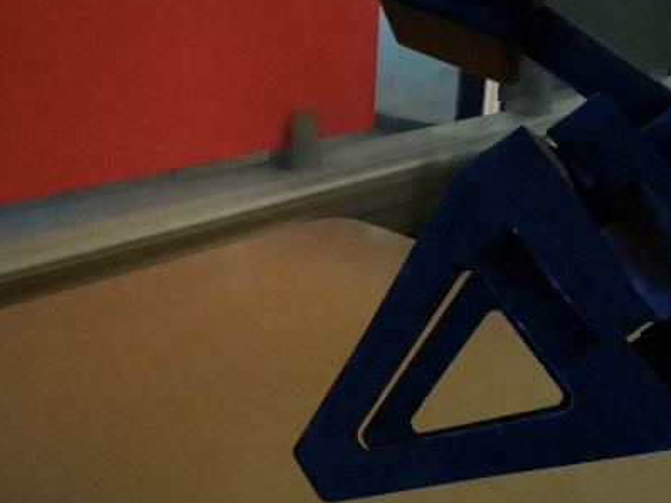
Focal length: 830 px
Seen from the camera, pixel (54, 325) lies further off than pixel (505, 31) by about 17.9 in.
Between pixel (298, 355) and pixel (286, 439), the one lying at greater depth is pixel (298, 355).
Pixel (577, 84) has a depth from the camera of 9.1 in.
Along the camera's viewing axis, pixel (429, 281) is 7.1 in out.
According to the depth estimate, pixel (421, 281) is 7.1 in from the camera.
